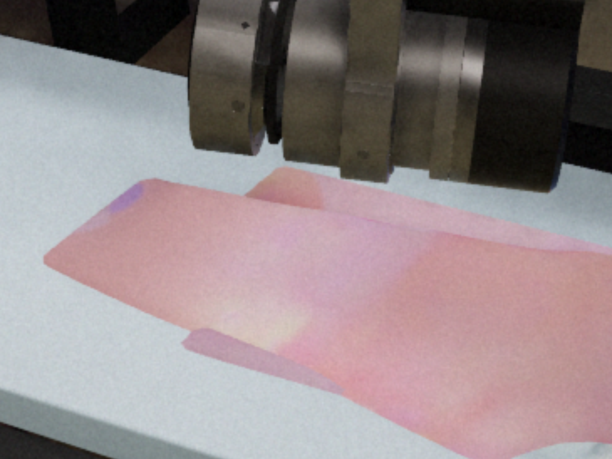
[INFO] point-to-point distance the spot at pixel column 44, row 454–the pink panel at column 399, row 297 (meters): 0.23
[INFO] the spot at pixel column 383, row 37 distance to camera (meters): 0.47
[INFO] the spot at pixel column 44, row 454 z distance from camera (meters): 1.02
